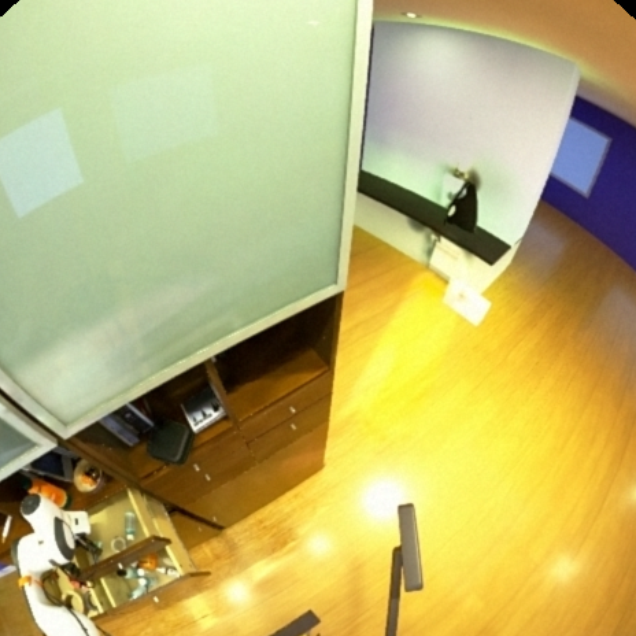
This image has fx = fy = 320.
1. Can you tell how far the drawer @ <288, 436> is from the camera (millimetres)? Reply in plain English.
The scene depth at the drawer @ <288, 436> is 1115 millimeters.
2. Can you tell if pixel <15, 468> is closer to the camera than pixel <250, 373>? Reply YES or NO.
YES.
3. Quick one: pixel <188, 601> nearer the lens than pixel <34, 469>? Reply YES or NO.
NO.
4. How far from the camera would you say pixel <309, 442> is (millimetres)? Reply in plain English.
Pixel <309, 442> sits 1289 millimeters from the camera.
5. what depth is pixel <461, 575> at
Report lengths in millimetres. Reply in plain English.
From the look of it, pixel <461, 575> is 1291 millimeters from the camera.
6. Distance, pixel <15, 468> to the drawer @ <288, 436> (millimetres)? Reply in plain English.
Taking depth into account, pixel <15, 468> and the drawer @ <288, 436> are 906 millimeters apart.
